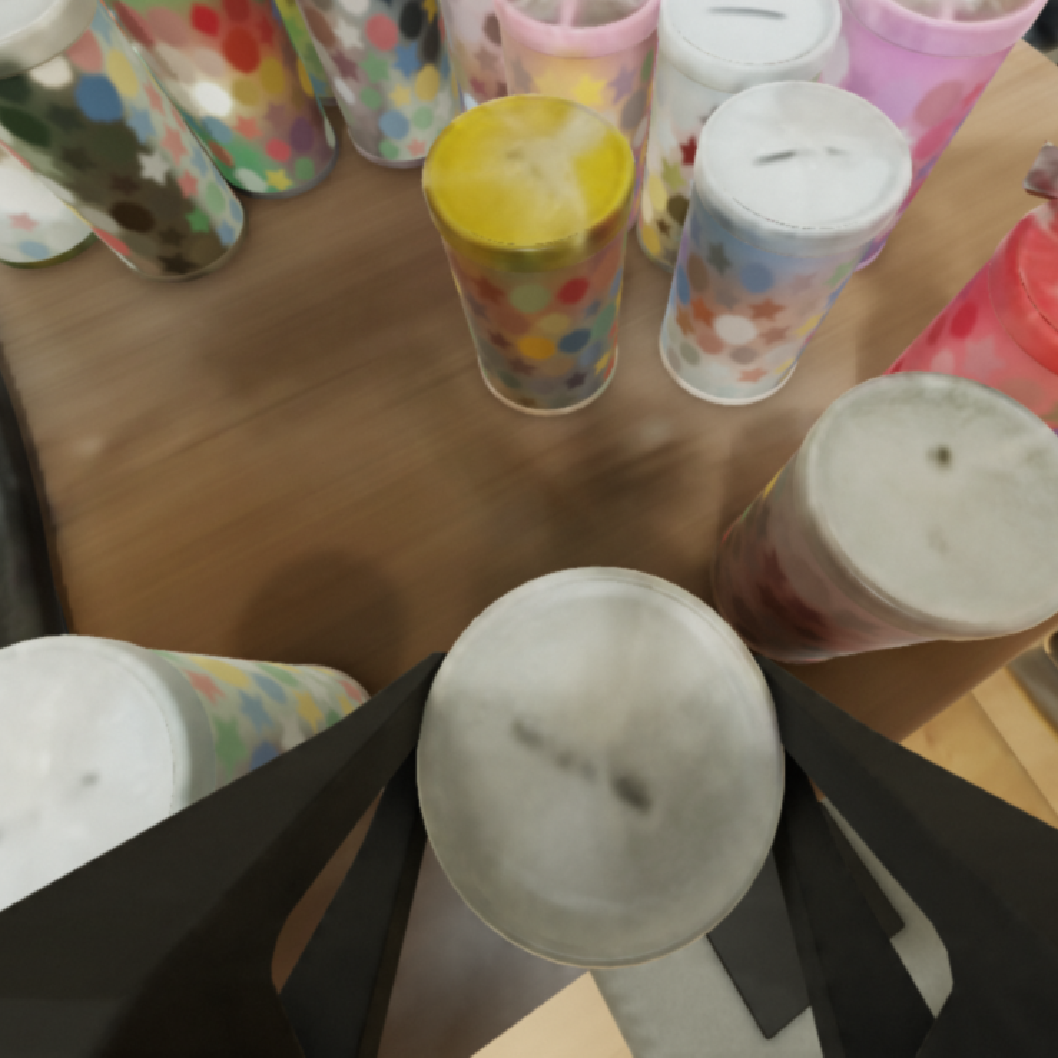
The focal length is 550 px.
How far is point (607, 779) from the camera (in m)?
0.09
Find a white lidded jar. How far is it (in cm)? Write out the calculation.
Location: (105, 152)
Edge pixels: (48, 189), (171, 103)
Apparent span = √((171 - 48)² + (189 - 103)²) = 150 px
Actual span ≈ 5.8 cm
Distance from the camera = focal length × actual span / apparent span = 550 × 5.8 / 150 = 21.3 cm
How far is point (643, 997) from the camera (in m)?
0.60
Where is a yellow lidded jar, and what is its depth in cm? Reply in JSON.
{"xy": [518, 318], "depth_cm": 17.8}
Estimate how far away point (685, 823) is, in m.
0.09
